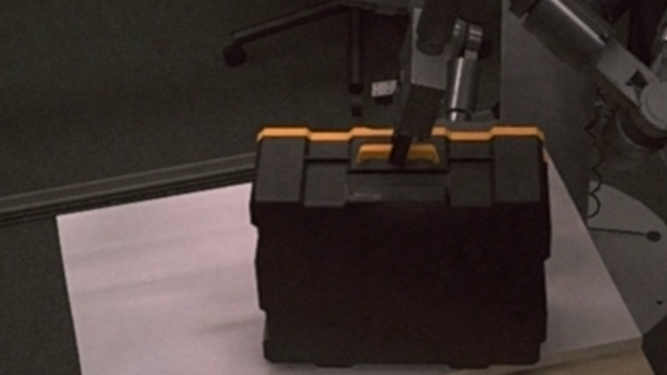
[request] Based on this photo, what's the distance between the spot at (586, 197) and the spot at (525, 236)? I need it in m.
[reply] 0.77
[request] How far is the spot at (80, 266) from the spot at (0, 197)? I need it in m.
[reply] 1.23
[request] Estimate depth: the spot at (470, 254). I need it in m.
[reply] 2.30
